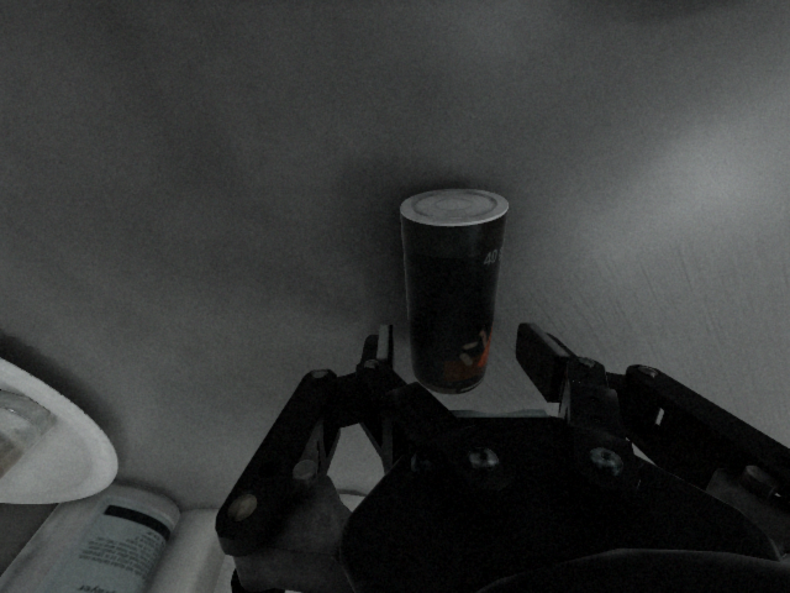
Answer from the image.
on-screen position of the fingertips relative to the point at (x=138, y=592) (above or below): above
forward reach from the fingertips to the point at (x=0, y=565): 3 cm
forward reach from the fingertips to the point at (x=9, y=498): 4 cm
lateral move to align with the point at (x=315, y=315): 8 cm to the left
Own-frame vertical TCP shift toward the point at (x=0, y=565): down
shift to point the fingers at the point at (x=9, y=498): 35 cm to the left; 17 cm down
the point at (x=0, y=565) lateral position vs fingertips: 37 cm to the left
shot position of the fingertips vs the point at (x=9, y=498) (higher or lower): higher
